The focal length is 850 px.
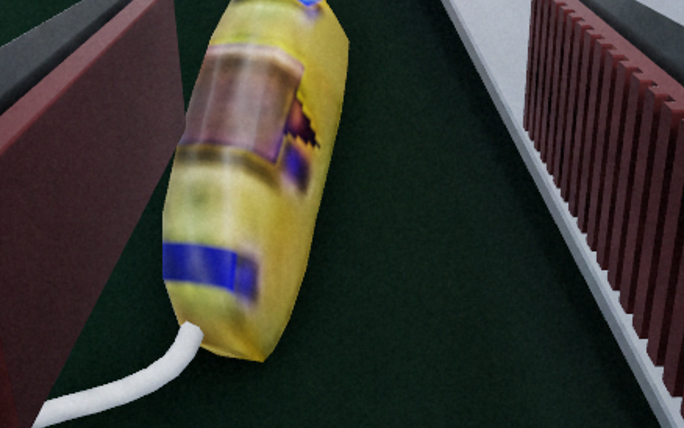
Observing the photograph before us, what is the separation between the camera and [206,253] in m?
0.17

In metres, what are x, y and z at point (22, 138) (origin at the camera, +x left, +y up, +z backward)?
(0.024, 0.006, -0.064)

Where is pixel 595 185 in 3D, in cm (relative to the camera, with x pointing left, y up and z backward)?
(-2.6, 0.3, -8.8)

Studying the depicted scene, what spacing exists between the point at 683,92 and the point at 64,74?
0.05m

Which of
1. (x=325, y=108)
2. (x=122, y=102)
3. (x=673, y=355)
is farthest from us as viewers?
(x=325, y=108)

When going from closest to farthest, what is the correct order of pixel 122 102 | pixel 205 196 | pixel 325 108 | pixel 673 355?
1. pixel 673 355
2. pixel 122 102
3. pixel 205 196
4. pixel 325 108

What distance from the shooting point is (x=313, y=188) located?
0.20 m

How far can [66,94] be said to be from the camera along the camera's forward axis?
0.07 metres

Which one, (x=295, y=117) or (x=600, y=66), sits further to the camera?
(x=295, y=117)

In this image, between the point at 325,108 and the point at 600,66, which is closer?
the point at 600,66

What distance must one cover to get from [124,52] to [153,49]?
0.01 m

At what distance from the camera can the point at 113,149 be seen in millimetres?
88

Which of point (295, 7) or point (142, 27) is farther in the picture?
point (295, 7)

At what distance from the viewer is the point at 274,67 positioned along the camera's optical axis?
17.8 cm

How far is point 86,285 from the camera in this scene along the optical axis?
0.260 ft

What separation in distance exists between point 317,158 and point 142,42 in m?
0.10

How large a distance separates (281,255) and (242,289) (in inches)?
0.56

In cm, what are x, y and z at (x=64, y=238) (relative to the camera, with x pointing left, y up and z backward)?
(2.4, -0.2, -7.3)

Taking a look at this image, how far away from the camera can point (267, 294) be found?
7.11 inches

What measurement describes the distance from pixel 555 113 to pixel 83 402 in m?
0.12

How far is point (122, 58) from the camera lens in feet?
0.30

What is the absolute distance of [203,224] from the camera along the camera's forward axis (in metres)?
0.17
